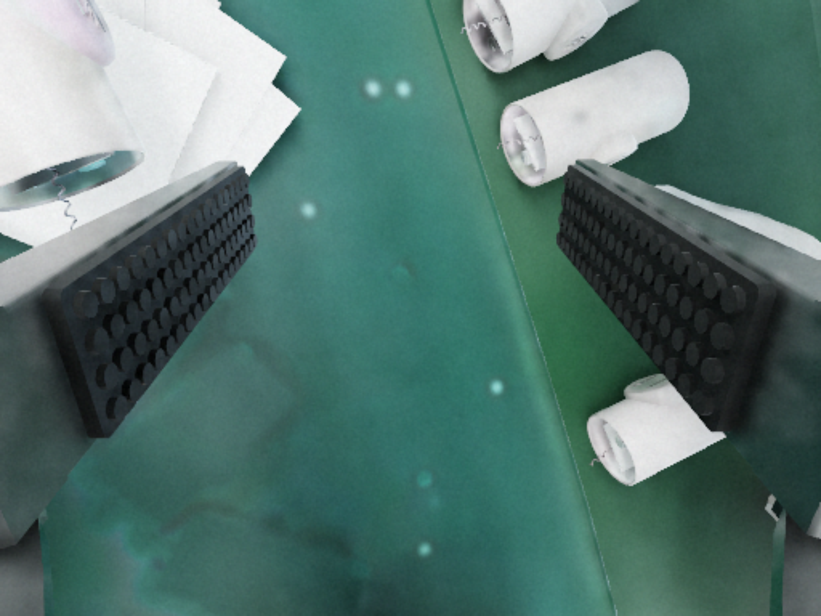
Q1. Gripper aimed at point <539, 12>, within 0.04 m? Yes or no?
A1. No

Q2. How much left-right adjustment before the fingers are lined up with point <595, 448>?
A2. 0.12 m to the right, roughly.

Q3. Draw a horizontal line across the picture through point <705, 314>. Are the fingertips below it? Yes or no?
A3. No.

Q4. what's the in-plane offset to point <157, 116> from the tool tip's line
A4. The offset is 0.10 m to the left and 0.01 m up.

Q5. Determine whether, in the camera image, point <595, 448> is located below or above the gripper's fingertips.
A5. In the camera image, point <595, 448> is below the gripper's fingertips.

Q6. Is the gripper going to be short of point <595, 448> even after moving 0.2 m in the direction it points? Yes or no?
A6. No

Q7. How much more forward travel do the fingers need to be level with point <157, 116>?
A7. 0.10 m from the fingertips.

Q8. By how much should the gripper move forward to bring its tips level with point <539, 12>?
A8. 0.16 m ahead.

